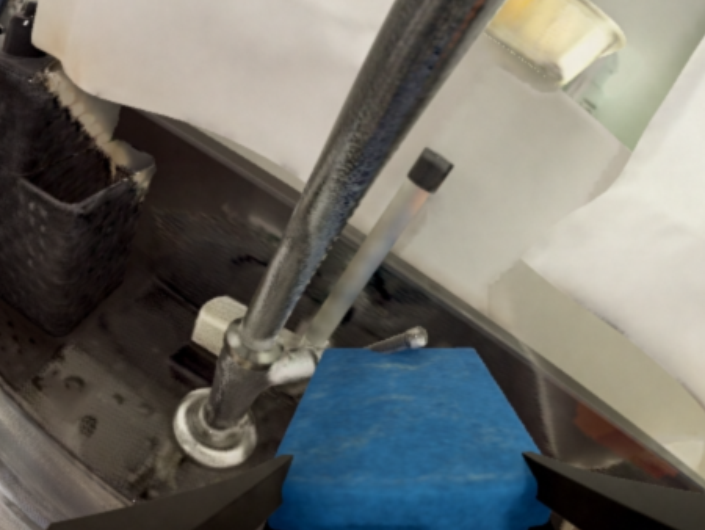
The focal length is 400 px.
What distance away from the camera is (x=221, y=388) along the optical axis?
0.534ft

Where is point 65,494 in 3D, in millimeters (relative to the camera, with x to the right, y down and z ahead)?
(-191, 139, 177)

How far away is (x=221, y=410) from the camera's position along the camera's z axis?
171 millimetres

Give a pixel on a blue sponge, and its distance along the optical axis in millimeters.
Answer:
(431,463), 89 millimeters

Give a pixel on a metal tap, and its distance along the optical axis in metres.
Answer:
(437, 8), 0.050 metres

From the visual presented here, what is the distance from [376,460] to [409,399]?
38 millimetres

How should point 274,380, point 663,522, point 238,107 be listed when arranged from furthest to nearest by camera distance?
point 274,380, point 238,107, point 663,522

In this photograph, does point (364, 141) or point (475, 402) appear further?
point (475, 402)

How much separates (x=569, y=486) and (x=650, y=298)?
8.3 centimetres

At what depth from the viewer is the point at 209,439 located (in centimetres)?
18.0

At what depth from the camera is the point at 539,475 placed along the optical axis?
7.5 cm

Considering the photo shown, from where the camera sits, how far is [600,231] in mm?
144

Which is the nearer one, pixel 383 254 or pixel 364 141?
pixel 364 141

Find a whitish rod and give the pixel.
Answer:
(367,264)

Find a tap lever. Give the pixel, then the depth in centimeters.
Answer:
[420,339], 16.1 centimeters

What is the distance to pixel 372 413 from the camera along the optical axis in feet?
0.387

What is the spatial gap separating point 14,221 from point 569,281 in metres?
0.255

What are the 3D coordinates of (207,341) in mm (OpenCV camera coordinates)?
(-89, 45, 228)

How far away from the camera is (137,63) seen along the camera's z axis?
94 millimetres

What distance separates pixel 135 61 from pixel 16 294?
0.524ft

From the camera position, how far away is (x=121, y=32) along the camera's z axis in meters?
0.088
